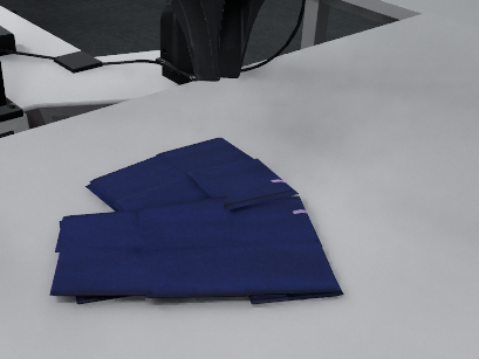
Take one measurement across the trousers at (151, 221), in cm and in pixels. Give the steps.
True size ≈ 23.9 cm
Edge pixels: (62, 221), (310, 221)
Size in pixels = 310 − 62 = 248 px
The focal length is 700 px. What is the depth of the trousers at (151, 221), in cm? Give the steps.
Depth = focal length × true size ÷ size in pixels = 700 × 23.9 ÷ 248 = 67.5 cm
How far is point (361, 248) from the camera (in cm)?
66.7
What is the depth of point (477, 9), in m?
1.325
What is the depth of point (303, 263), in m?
0.628
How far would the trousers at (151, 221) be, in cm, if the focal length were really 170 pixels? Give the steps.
Depth = focal length × true size ÷ size in pixels = 170 × 23.9 ÷ 248 = 16.4 cm
